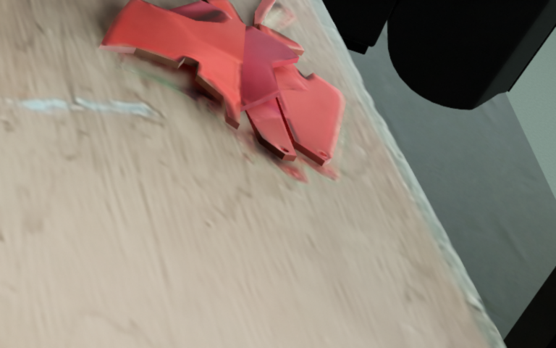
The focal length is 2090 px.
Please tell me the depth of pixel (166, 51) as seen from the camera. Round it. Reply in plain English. From the viewpoint of this photo, pixel (166, 51) is 55 centimeters away.
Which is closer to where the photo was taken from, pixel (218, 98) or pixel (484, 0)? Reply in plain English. Between pixel (218, 98) and pixel (484, 0), the one more in the foreground is pixel (218, 98).
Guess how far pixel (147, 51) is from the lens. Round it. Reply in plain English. The camera's distance to pixel (147, 51) comes out to 54 centimeters.
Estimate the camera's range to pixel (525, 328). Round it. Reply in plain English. The range from the camera to pixel (525, 328) is 113 centimeters.
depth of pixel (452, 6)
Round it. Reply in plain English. The range from the camera to pixel (452, 6) is 121 centimeters.
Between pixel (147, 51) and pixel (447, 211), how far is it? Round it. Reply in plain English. The 3D distance between pixel (447, 211) and pixel (147, 51) comes to 199 centimeters.
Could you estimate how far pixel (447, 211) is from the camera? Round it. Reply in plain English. The depth of pixel (447, 211) is 252 centimeters.
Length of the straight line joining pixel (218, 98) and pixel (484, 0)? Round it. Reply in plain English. The estimated distance from pixel (484, 0) to pixel (218, 98) is 68 centimeters.
